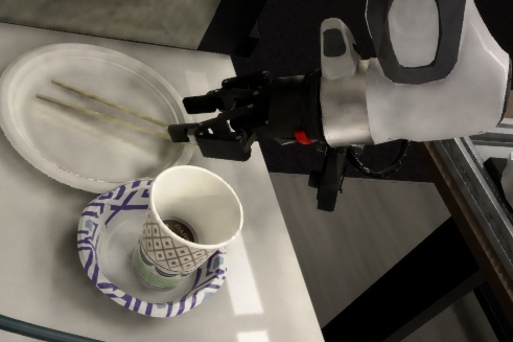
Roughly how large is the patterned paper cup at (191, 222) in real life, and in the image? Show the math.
Physical size ≈ 12.3 cm
Endpoints: (175, 287), (205, 169)
Apparent size = √((205 - 175)² + (287 - 169)²) = 122 px
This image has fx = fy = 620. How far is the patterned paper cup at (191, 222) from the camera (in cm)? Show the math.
Depth = focal length · physical size / apparent size = 620 · 12.3 / 122 = 62.5 cm
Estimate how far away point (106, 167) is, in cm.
68.8
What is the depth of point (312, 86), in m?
0.630
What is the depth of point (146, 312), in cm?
56.8
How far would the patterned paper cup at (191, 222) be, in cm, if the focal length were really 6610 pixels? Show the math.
Depth = focal length · physical size / apparent size = 6610 · 12.3 / 122 = 666.4 cm
